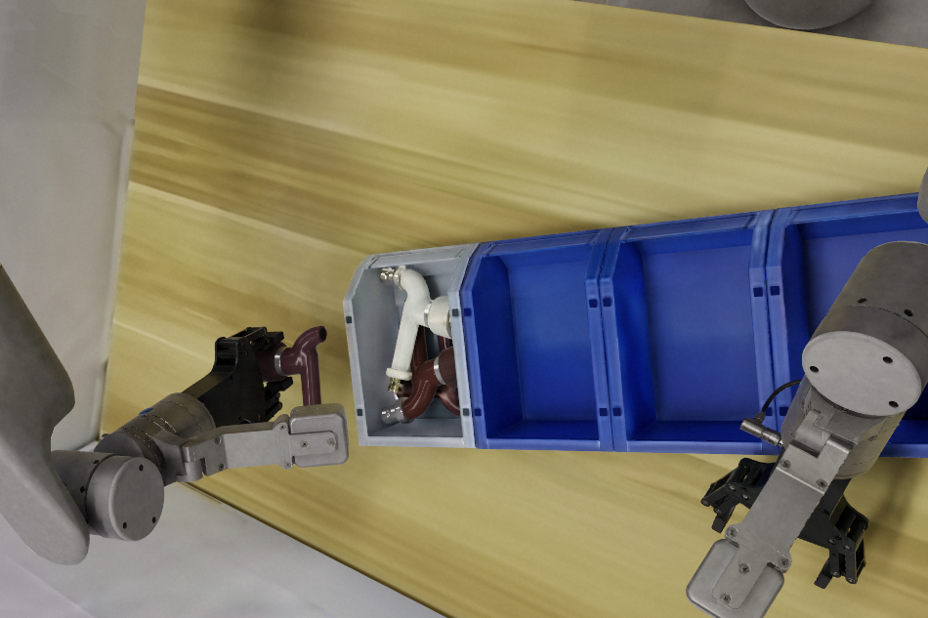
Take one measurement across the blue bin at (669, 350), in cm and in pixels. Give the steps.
Real size ≈ 18.4 cm
Edge pixels: (686, 218), (690, 453)
Size in the image = √((690 − 686)² + (453 − 218)²) = 235 px
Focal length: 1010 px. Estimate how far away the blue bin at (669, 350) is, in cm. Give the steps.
Depth = focal length × real size ÷ size in the image = 1010 × 18.4 ÷ 235 = 79.1 cm
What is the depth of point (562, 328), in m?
0.902
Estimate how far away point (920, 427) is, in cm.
72.8
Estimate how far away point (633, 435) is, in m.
0.817
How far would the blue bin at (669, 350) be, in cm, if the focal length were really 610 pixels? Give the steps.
Depth = focal length × real size ÷ size in the image = 610 × 18.4 ÷ 235 = 47.8 cm
